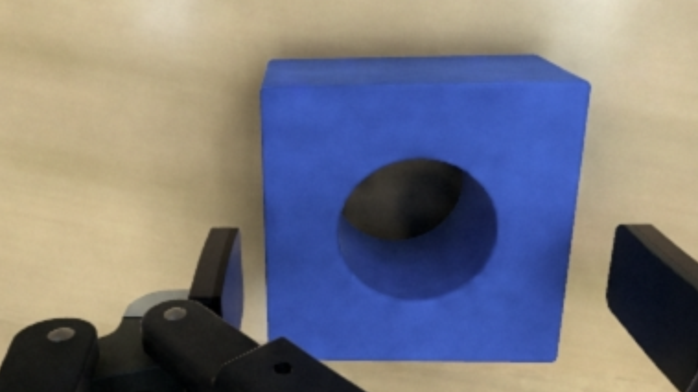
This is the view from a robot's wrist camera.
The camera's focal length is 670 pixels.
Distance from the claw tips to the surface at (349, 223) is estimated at 1.3 inches.
